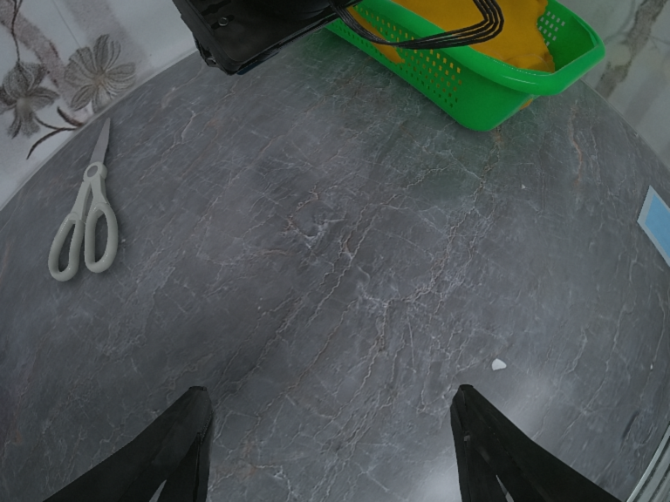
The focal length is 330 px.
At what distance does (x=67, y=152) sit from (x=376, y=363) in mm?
412

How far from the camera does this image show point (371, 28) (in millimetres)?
272

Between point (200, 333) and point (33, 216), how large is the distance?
0.880 ft

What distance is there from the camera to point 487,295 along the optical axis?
23.1 cm

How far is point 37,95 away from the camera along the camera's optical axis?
0.830ft

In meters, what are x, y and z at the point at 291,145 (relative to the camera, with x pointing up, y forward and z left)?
(0.095, 0.281, 0.039)

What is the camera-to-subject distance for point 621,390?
19.7 centimetres

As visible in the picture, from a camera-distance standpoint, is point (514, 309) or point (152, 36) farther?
point (152, 36)

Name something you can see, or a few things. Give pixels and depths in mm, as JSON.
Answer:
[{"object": "white scissors", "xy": [86, 217], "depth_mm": 253}, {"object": "green basket", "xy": [575, 42], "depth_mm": 262}]

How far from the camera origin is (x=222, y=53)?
0.127 m

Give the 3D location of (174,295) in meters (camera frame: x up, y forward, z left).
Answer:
(-0.035, 0.231, 0.125)

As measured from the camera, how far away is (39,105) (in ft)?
0.863

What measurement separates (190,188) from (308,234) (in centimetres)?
11.6

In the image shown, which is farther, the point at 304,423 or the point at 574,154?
the point at 574,154

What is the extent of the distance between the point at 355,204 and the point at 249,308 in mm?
115

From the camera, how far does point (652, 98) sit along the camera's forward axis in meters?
0.303

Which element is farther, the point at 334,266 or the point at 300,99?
the point at 300,99

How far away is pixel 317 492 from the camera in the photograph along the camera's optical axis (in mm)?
181
